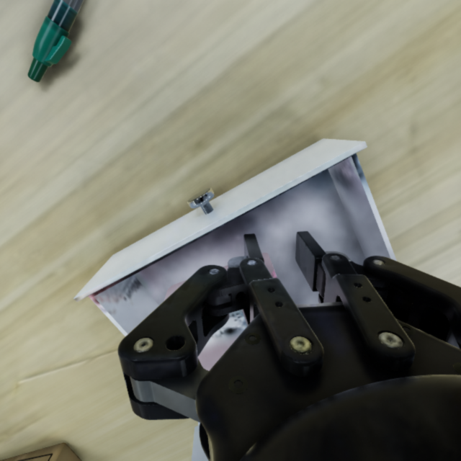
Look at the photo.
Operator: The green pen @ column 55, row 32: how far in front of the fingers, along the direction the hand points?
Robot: 0.8 centimeters
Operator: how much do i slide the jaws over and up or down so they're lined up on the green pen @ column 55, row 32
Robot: 11.8 centimeters to the left, 11.8 centimeters up
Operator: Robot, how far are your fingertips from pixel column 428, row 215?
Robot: 11.3 centimeters
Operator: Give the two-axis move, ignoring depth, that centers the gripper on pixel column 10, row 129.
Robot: 16.2 centimeters to the left, 7.2 centimeters up
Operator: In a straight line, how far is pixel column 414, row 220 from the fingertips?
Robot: 10.4 centimeters
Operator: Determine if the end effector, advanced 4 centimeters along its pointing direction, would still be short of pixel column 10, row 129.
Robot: no
